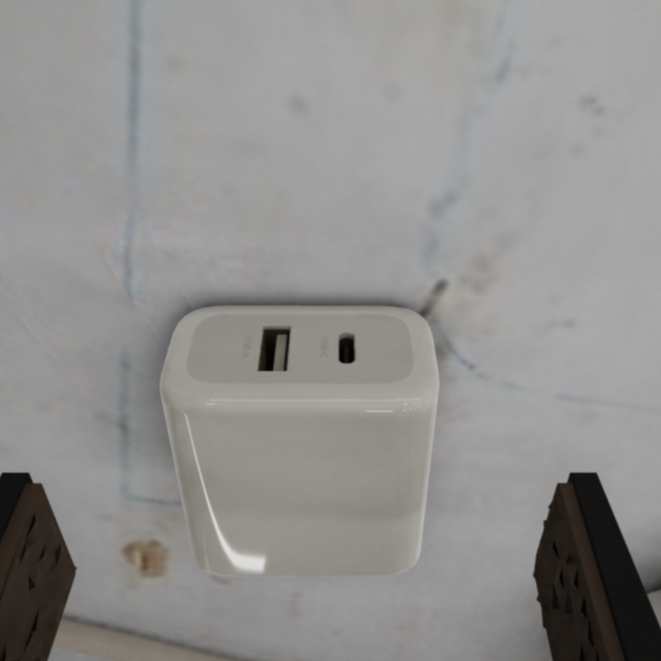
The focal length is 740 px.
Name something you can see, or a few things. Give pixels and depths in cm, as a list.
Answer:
- white usb wall charger (265,484): 13.1 cm

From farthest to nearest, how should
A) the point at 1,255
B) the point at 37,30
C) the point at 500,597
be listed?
1. the point at 500,597
2. the point at 1,255
3. the point at 37,30

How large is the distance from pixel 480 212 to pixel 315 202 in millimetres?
29

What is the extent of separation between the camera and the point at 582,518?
0.108m

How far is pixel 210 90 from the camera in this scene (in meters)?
0.115

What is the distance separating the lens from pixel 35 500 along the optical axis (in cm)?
11.3

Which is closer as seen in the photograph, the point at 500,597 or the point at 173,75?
the point at 173,75

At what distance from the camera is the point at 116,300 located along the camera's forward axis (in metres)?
0.141

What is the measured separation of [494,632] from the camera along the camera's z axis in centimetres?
21.4

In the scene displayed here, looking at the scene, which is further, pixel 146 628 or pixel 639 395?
pixel 146 628

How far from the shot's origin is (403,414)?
4.72 inches

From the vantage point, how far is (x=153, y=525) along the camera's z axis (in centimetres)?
18.4

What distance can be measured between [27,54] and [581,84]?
0.085m

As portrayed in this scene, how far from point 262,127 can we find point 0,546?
2.90 inches

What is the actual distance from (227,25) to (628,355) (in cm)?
9.9

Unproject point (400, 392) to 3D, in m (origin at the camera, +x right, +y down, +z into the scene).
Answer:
(0.011, 0.010, 0.120)

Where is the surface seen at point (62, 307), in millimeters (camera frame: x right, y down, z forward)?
(-51, -4, 142)

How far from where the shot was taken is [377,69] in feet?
0.368
